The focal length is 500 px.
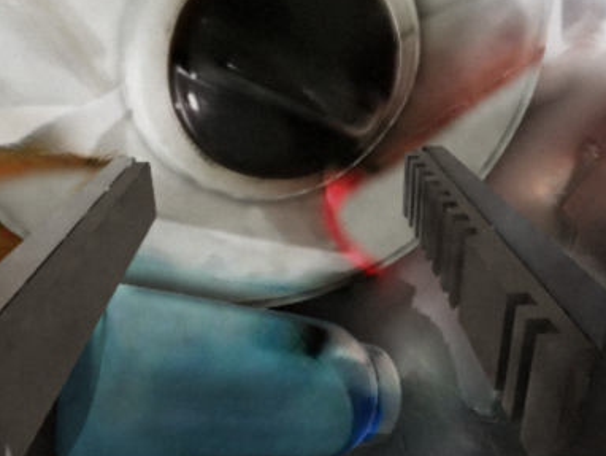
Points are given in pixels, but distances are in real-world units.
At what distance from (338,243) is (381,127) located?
56 millimetres

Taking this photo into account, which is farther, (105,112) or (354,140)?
(354,140)

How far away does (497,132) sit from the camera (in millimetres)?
214

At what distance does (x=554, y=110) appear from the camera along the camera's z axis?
0.829 feet

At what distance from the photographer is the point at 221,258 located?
0.206m

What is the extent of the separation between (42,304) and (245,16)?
120 mm

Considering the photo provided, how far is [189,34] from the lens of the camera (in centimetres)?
14.5

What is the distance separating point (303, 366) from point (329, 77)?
0.400ft

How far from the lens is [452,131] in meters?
0.203

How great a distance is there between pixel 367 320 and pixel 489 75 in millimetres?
154

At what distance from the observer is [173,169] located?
0.579ft

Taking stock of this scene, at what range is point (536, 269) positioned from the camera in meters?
0.054

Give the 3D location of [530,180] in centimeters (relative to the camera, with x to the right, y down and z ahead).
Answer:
(12.0, -2.7, 27.0)

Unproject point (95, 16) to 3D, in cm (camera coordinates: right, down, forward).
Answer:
(-6.3, -6.5, 14.3)

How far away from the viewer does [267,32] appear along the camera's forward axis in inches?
5.87

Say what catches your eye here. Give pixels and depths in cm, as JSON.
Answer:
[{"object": "blue bottle", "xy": [267, 407], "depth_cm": 20.4}]
